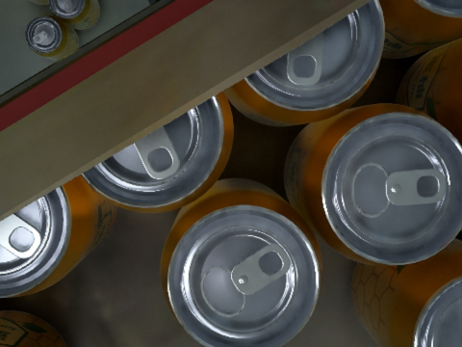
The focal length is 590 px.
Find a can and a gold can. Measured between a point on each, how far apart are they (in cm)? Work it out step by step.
Can: pixel (55, 41), depth ≈ 92.5 cm
Gold can: pixel (408, 214), depth ≈ 22.6 cm
Gap in the image plane ≈ 40.7 cm
Depth gap = 92.5 − 22.6 = 69.9 cm
Distance = √(gap in the image plane² + depth gap²) = √(40.7² + 69.9²) = 80.9 cm
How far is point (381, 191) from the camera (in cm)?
22.5
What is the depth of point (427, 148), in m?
0.223
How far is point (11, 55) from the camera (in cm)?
101.5
